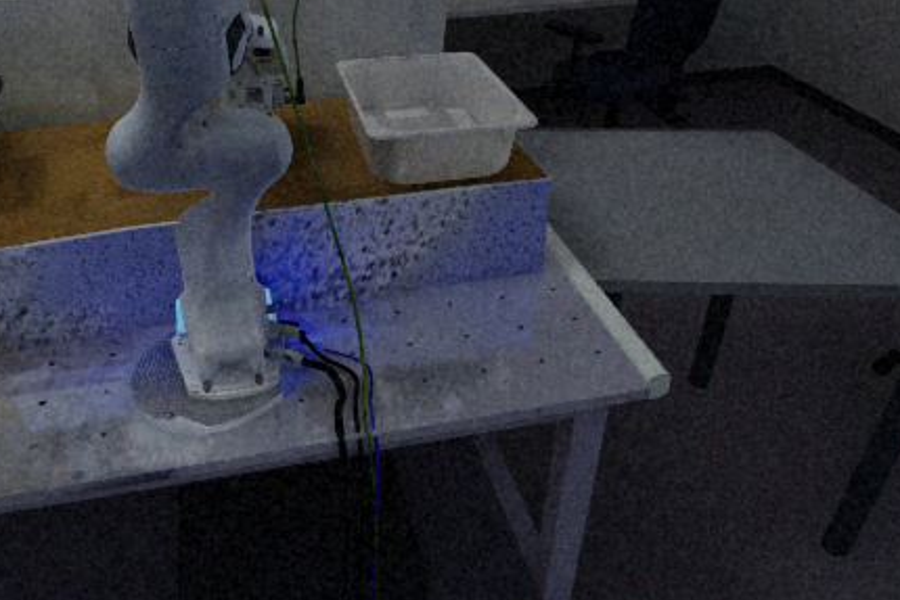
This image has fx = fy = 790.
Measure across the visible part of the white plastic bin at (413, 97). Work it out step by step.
Actual size ≈ 33.4 cm
Edges: (352, 124), (529, 109)
Size in the image = √((529 − 352)² + (124 − 109)²) = 178 px
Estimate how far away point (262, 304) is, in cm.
124.6
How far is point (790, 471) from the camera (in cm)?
215.1
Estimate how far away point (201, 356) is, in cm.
118.1
